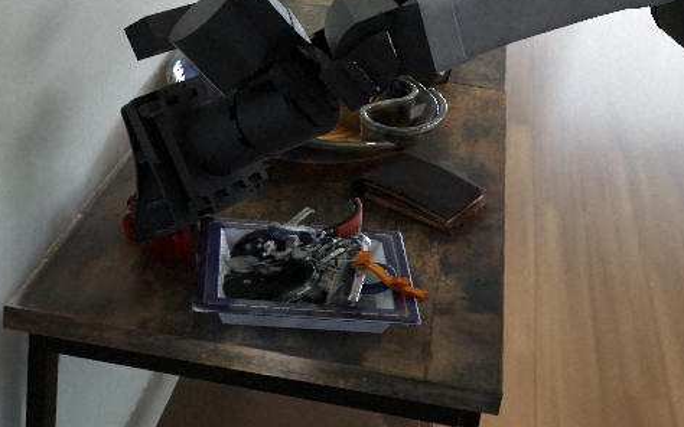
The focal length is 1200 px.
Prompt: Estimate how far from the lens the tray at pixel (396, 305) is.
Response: The depth is 34.5 inches.

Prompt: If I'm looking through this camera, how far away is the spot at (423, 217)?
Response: Its depth is about 41.5 inches.

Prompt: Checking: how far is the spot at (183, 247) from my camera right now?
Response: That's 37.0 inches.

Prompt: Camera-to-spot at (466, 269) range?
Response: Close to 39.1 inches.

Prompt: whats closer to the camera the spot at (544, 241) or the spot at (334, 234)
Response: Going with the spot at (334, 234).

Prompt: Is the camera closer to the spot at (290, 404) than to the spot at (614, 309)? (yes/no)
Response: yes

